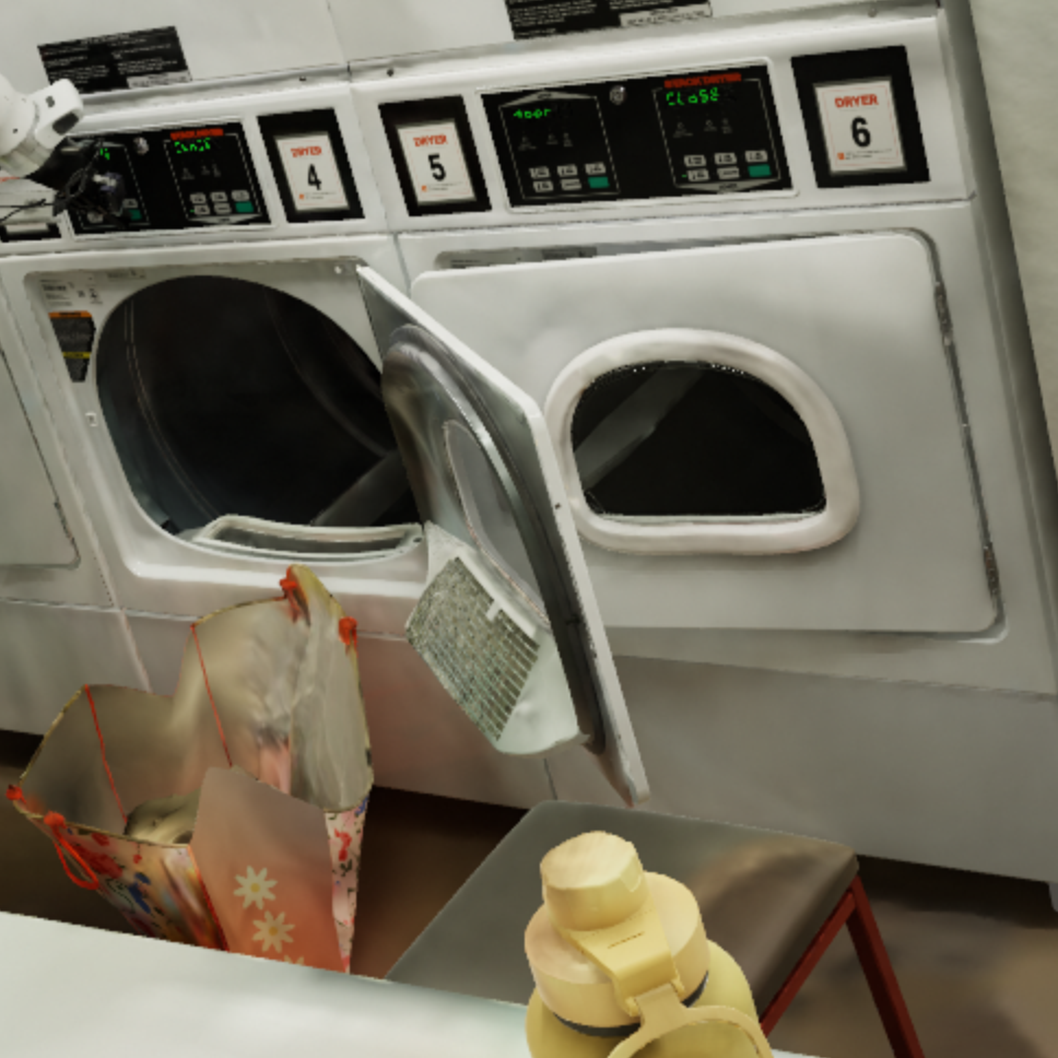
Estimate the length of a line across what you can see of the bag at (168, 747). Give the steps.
True size ~ 44.5 cm
Edges: (46, 732), (373, 774)
Apparent size = sqrt((373 - 46)**2 + (774 - 732)**2) = 330 px
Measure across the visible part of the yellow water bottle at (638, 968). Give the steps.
True size ~ 8.7 cm
Edges: (531, 968), (740, 968)
Apparent size = 740 - 531 = 209 px
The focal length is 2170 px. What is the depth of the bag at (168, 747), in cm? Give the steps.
Depth = focal length * true size / apparent size = 2170 * 44.5 / 330 = 292.6 cm
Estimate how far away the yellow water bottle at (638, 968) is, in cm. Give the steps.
Depth = focal length * true size / apparent size = 2170 * 8.7 / 209 = 90.3 cm
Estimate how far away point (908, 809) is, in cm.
250.0
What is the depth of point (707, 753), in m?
2.64
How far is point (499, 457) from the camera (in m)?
2.17
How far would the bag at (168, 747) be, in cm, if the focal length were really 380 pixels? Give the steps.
Depth = focal length * true size / apparent size = 380 * 44.5 / 330 = 51.2 cm
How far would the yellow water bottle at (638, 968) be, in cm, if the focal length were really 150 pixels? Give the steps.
Depth = focal length * true size / apparent size = 150 * 8.7 / 209 = 6.2 cm
